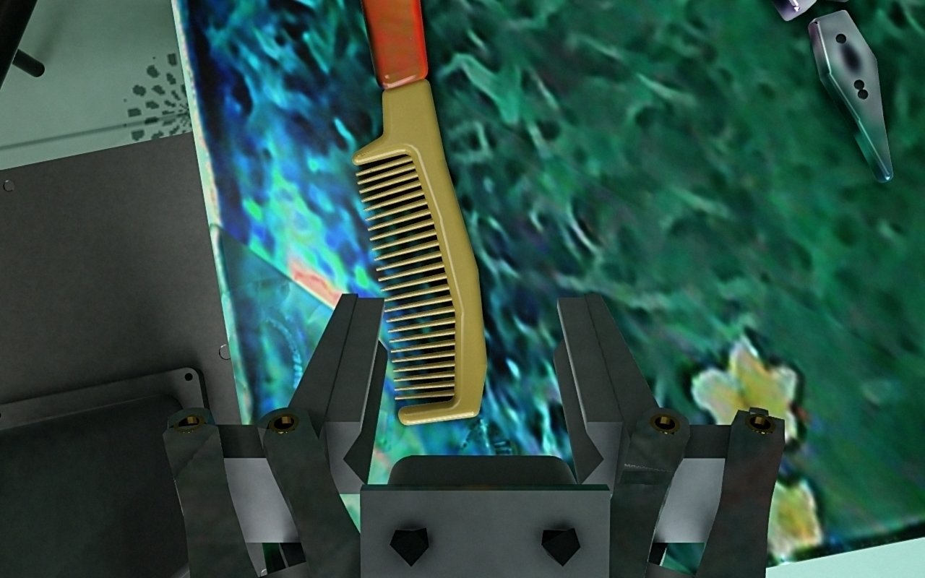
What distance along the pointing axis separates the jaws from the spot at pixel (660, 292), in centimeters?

5.8 centimeters.

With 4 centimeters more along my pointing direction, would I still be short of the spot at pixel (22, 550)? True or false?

true

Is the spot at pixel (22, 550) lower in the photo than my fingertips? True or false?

True.

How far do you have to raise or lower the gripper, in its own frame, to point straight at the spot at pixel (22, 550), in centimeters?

It's 17.6 centimeters down in the gripper's frame.

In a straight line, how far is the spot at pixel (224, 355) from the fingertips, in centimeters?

About 43.8 centimeters from the spot at pixel (224, 355).

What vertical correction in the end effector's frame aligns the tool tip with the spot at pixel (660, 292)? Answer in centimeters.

Shift 2.1 centimeters down.

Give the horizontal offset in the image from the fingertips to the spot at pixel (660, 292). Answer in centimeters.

Close to 7.3 centimeters to the right.

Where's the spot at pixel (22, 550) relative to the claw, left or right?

Looks like left.

